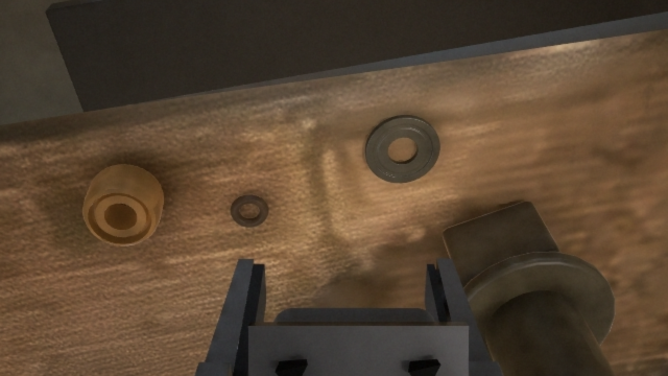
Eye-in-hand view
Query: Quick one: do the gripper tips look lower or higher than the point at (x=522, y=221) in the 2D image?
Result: lower
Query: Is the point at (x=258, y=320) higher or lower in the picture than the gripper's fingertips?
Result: lower
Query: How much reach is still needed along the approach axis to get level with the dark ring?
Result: 0.076 metres
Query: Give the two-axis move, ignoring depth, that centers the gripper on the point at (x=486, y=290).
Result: 0.048 metres right, then 0.029 metres down
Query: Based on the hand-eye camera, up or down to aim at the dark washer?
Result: up
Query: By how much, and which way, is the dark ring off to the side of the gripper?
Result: 0.030 metres left
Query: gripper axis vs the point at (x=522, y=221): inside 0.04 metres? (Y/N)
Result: N
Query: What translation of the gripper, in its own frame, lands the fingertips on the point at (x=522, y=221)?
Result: 0.068 metres right, then 0.024 metres down, then 0.074 metres forward
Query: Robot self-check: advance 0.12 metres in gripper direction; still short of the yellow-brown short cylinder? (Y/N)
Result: N
